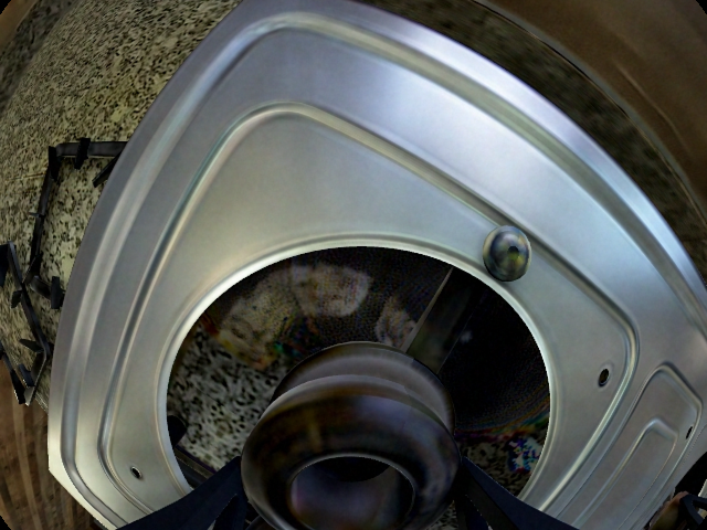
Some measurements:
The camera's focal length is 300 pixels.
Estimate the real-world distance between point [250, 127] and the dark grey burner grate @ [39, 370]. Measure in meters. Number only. 0.409
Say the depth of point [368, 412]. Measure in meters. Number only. 0.079
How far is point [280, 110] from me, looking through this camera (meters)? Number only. 0.093
